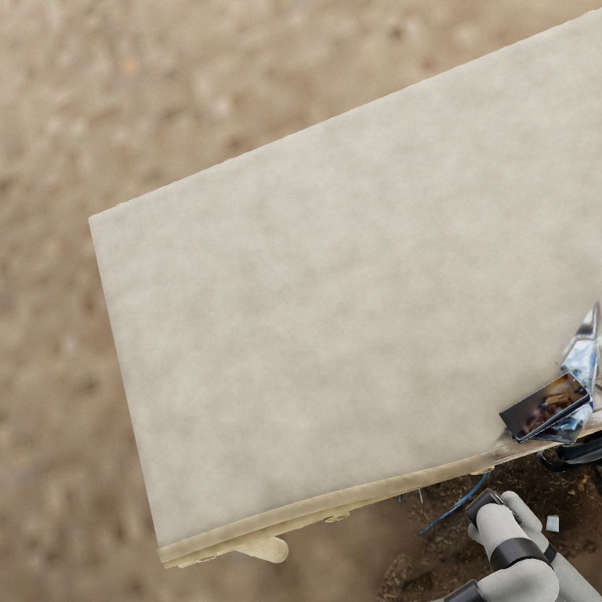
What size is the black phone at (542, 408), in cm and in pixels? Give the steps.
Real size: about 16.1 cm
Edge pixels: (508, 429), (582, 385)
Size in the image = sqrt((582 - 508)^2 + (429 - 385)^2) = 86 px
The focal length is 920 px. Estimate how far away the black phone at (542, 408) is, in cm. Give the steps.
Depth = focal length * real size / size in the image = 920 * 16.1 / 86 = 172.2 cm
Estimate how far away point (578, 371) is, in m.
1.787
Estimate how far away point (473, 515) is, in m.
1.715
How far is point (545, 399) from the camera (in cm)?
178.1
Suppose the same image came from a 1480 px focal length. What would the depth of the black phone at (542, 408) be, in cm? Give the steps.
Depth = focal length * real size / size in the image = 1480 * 16.1 / 86 = 277.1 cm
